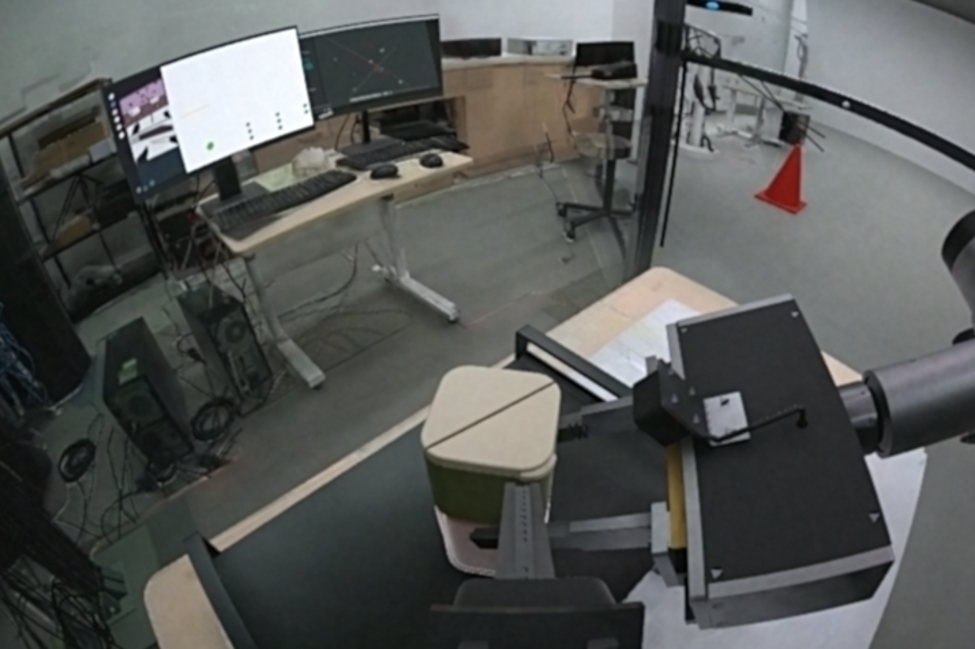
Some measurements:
[request] lateral delta fingertips to the spot at (347, 461)
(Unit: centimetres) Roughly is fine.
[reply] My estimate is 21 cm left.
[request] relative position of the spot at (512, 401) wrt fingertips in gripper coords
(Unit: centimetres) Roughly is fine.
[reply] 0 cm left, 2 cm up and 5 cm forward to get there.
[request] The spot at (347, 461) — how far ahead of the fingertips along the approach axis (centimetres)? Roughly is fine.
[reply] About 33 cm.
[request] With a tolerance of 2.1 cm, is the gripper pointed at the spot at (588, 409)?
[reply] No
